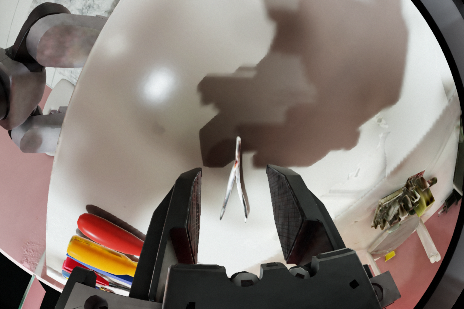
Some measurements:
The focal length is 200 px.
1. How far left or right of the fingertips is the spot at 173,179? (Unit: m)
0.039 m left.
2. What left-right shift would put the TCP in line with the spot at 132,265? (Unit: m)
0.102 m left.
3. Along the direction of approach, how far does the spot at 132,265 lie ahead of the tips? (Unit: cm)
About 1.0 cm.
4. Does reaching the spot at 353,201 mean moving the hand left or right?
Right.
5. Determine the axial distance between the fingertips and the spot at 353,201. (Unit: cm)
About 1.2 cm.
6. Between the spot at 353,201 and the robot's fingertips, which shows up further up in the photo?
The robot's fingertips.
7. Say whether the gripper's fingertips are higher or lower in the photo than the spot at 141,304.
Higher.
